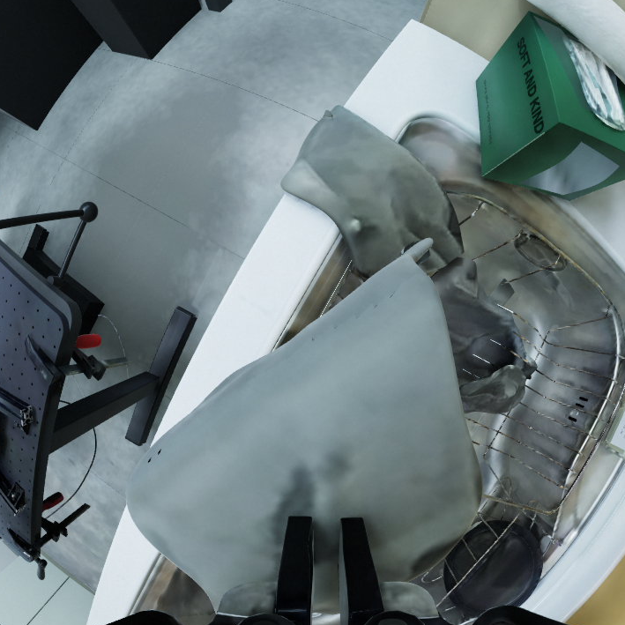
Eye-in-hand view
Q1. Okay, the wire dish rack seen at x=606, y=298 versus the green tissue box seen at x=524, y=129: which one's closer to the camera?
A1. green tissue box

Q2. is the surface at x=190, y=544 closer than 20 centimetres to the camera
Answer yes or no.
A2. yes

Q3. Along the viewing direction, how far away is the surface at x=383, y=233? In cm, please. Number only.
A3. 26.6

